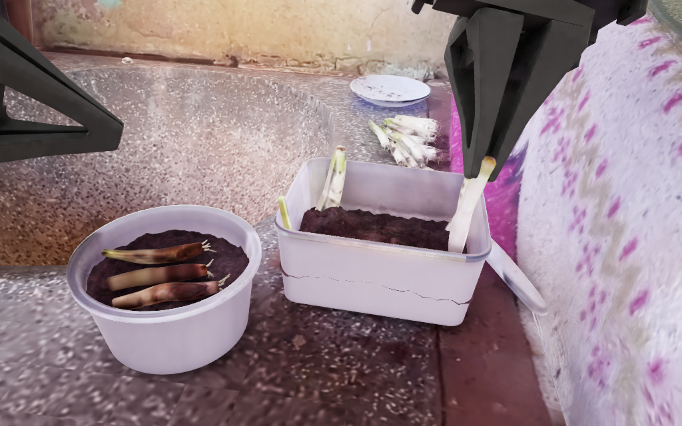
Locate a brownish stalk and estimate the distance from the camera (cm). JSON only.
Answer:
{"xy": [182, 273], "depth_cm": 27.2}

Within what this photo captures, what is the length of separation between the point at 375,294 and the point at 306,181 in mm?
106

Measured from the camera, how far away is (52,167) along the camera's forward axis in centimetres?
68.9

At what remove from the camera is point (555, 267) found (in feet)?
1.11

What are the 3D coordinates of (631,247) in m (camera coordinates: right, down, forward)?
(0.156, 0.018, 0.268)

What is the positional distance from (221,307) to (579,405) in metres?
0.20

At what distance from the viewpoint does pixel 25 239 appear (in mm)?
632

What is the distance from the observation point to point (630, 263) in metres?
0.27

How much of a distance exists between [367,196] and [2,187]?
1.698 ft

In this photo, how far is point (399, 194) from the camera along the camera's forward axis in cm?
37.1

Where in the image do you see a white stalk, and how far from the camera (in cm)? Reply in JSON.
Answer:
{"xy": [465, 213], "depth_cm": 27.0}

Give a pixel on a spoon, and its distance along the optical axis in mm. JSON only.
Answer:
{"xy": [495, 261], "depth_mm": 349}

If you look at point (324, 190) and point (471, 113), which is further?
point (324, 190)

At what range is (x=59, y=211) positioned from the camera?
68.5cm

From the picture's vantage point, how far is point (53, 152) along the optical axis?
0.837ft

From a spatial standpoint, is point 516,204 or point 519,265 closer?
point 519,265

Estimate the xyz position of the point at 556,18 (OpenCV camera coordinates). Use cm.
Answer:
(9.7, -8.8, 22.4)

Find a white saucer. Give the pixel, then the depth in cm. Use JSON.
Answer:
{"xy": [396, 85], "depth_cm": 69.6}

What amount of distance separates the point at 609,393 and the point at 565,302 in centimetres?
7.1

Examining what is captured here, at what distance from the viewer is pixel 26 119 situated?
2.197 ft

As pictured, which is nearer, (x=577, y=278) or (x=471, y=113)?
(x=471, y=113)
